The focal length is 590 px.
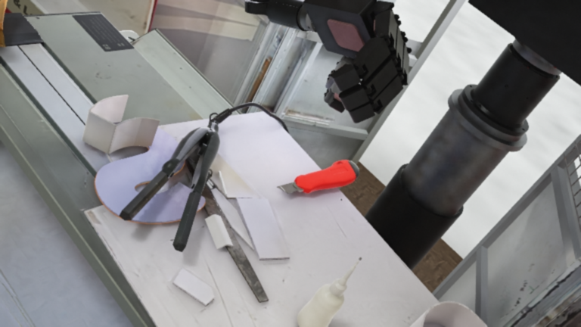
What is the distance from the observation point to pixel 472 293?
2.011 metres

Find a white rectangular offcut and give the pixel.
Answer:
(274,250)

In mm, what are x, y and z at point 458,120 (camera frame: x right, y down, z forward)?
(326, -83, 1148)

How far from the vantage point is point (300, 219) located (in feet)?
2.921

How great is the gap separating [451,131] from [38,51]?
77.0 centimetres

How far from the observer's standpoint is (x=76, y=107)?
0.871 meters

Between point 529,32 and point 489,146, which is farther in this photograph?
point 489,146

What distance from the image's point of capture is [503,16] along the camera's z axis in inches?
41.16

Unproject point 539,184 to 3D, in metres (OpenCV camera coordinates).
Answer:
(0.807, 0.068, 1.913)

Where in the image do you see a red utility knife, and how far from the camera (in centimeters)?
(322,179), 95.4 centimeters

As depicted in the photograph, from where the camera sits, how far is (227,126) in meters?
0.986

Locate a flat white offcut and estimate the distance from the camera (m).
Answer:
(232, 187), 0.871 m

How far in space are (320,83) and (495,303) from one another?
90.9 cm

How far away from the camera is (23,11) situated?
1.841 meters

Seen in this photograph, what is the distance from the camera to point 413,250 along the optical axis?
1.320 m

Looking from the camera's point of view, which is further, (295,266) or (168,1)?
(168,1)

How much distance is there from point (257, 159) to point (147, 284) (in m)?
0.324

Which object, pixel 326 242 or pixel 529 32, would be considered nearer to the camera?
pixel 326 242

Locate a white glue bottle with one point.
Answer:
(330, 303)

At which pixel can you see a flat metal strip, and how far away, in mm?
(255, 284), 750 mm

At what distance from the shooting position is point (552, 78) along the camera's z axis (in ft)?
3.606

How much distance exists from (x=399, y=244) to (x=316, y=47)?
0.816 meters
